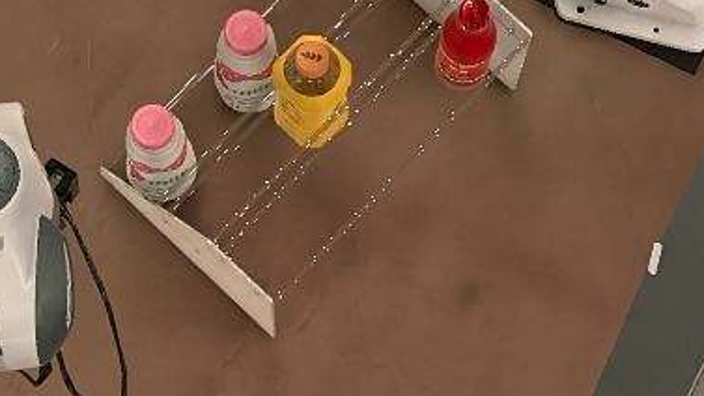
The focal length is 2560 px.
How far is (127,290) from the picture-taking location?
98.78 inches

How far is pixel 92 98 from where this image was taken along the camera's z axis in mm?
2548

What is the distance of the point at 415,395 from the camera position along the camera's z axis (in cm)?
249.3

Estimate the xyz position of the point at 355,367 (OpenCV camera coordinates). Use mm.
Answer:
(4, 165, 2498)

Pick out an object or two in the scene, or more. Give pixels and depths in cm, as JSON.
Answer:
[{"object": "red soda bottle", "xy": [458, 62], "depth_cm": 226.5}]

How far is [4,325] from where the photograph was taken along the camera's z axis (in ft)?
6.17

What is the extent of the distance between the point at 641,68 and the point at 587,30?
0.07 meters

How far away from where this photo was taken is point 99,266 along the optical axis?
2.51 meters

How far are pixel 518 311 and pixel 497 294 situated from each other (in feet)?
0.09

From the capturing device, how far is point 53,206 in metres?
1.99

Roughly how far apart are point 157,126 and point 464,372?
405mm

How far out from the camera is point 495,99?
2.56 meters

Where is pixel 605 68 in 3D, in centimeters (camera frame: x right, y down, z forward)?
(25.5, -13.0, 256.3)

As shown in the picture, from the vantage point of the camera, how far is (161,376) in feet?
8.18
